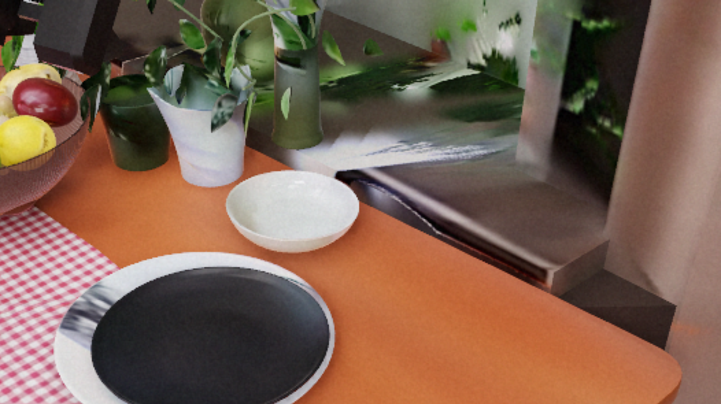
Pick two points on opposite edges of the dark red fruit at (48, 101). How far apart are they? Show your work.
True size ≈ 7.1 cm
Edge pixels: (14, 90), (78, 112)
Size in the image = √((78 - 14)² + (112 - 90)²) = 68 px
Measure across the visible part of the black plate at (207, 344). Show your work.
True size ≈ 22.1 cm
Edge pixels: (91, 363), (328, 323)
Size in the image = √((328 - 91)² + (363 - 323)²) = 240 px
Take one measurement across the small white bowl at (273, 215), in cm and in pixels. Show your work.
True size ≈ 14.4 cm
Edge pixels: (227, 211), (359, 211)
Size in the image = 359 - 227 = 132 px
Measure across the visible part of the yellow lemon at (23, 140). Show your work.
True size ≈ 4.5 cm
Edge pixels: (13, 118), (31, 157)
Size in the image = √((31 - 13)² + (157 - 118)²) = 43 px
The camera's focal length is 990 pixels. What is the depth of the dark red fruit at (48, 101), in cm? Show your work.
Depth = focal length × true size / size in the image = 990 × 7.1 / 68 = 103.4 cm
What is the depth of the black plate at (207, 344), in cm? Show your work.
Depth = focal length × true size / size in the image = 990 × 22.1 / 240 = 91.2 cm
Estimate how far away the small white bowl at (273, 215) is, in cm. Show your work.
Depth = focal length × true size / size in the image = 990 × 14.4 / 132 = 108.0 cm
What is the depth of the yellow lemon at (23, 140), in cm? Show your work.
Depth = focal length × true size / size in the image = 990 × 4.5 / 43 = 103.6 cm
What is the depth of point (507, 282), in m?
1.019
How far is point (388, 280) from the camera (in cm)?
102.6
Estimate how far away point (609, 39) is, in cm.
101.0
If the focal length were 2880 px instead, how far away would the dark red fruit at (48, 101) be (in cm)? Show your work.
Depth = focal length × true size / size in the image = 2880 × 7.1 / 68 = 300.7 cm
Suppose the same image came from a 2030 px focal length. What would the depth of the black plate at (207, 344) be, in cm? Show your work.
Depth = focal length × true size / size in the image = 2030 × 22.1 / 240 = 186.9 cm
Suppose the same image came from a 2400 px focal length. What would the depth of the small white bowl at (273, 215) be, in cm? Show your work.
Depth = focal length × true size / size in the image = 2400 × 14.4 / 132 = 261.8 cm
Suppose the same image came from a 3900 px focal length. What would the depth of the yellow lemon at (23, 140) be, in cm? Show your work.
Depth = focal length × true size / size in the image = 3900 × 4.5 / 43 = 408.1 cm
